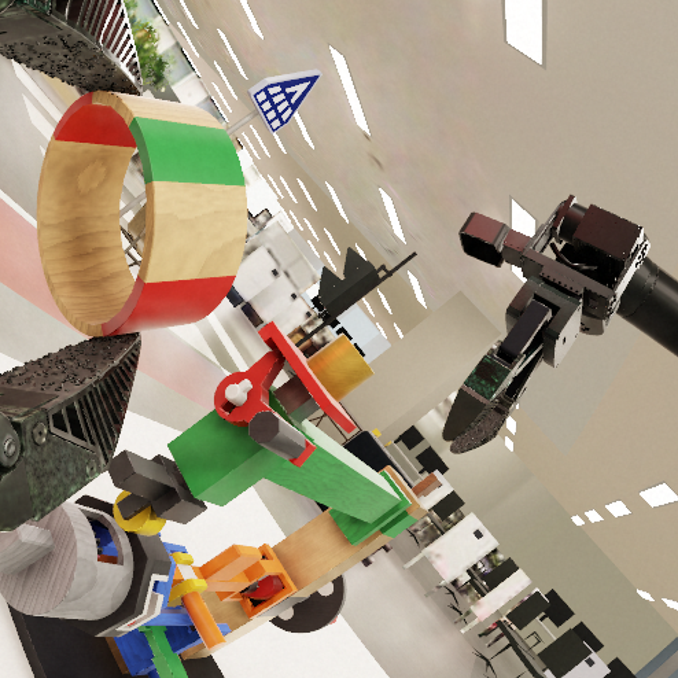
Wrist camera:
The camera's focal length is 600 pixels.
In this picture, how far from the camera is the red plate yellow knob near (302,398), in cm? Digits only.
26.0
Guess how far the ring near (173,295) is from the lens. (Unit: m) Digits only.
0.164
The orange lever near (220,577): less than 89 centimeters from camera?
Yes.
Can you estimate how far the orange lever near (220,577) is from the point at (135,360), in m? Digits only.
0.264
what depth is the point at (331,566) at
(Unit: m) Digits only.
0.460
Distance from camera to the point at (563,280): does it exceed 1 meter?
No.
